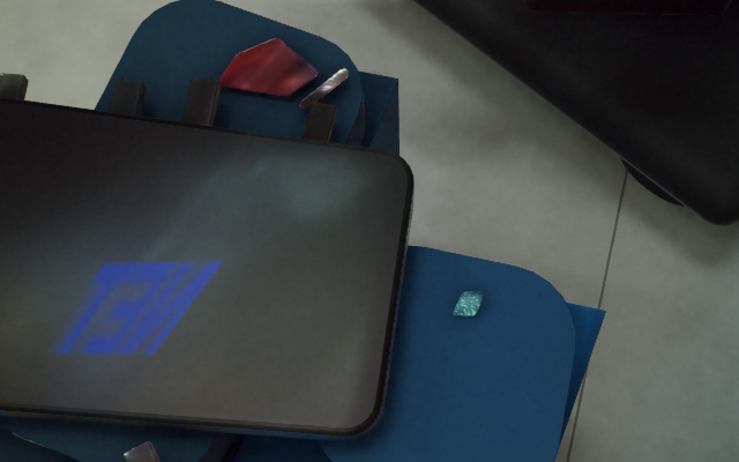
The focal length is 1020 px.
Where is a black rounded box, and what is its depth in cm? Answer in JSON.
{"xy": [210, 325], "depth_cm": 45.4}
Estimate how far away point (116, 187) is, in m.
0.475
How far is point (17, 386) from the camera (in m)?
0.449
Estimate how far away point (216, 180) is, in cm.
47.4
